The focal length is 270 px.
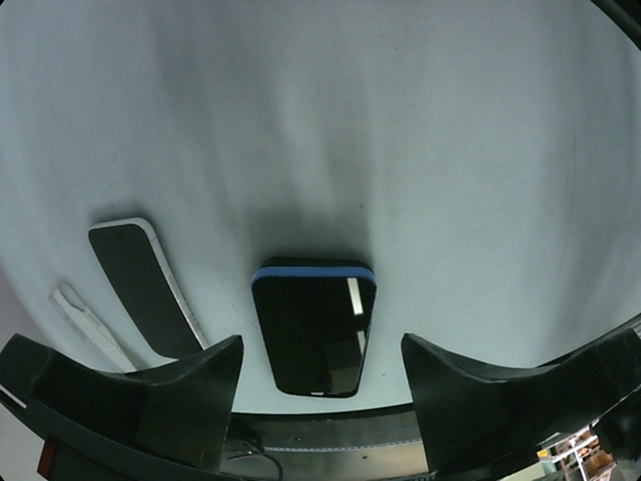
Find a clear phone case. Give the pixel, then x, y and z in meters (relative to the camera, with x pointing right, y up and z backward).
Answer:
(62,306), at (-0.314, -0.080, -0.221)

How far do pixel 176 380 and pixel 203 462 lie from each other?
0.139 feet

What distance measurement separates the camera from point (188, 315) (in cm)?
19.2

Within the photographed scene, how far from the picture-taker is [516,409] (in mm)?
46

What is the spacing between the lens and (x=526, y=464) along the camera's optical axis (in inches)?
1.82

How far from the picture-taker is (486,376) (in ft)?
0.208

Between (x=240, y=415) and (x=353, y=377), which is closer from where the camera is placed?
(x=353, y=377)

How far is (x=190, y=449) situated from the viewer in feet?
0.222

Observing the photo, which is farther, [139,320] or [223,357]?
[139,320]

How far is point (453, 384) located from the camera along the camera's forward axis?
0.077 metres

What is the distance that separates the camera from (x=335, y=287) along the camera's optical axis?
5.78 inches

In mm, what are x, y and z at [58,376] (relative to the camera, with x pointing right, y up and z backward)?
(-48, -25, -29)

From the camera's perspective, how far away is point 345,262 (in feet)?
0.527

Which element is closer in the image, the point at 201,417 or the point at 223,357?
the point at 201,417

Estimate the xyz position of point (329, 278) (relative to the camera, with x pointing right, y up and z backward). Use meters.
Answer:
(0.005, -0.020, -0.143)

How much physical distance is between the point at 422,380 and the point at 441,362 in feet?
0.077

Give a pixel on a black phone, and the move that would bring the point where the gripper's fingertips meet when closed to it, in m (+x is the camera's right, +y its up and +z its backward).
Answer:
(290, 316), offset (-0.019, 0.002, -0.027)

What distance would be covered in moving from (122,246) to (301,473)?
0.612m

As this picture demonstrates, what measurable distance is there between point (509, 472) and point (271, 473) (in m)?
0.673
